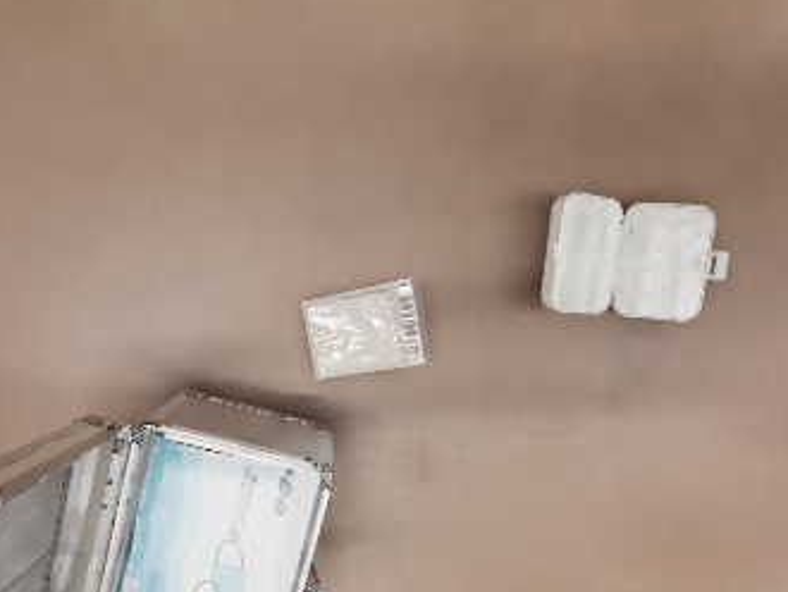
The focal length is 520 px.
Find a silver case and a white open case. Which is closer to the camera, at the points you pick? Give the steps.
Silver case: pixel (34, 581), depth ≈ 37.8 cm
White open case: pixel (665, 285), depth ≈ 49.6 cm
Compare the depths: 37.8 < 49.6
Answer: silver case
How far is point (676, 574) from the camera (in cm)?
55.7
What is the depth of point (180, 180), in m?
0.501
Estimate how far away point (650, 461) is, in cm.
54.2
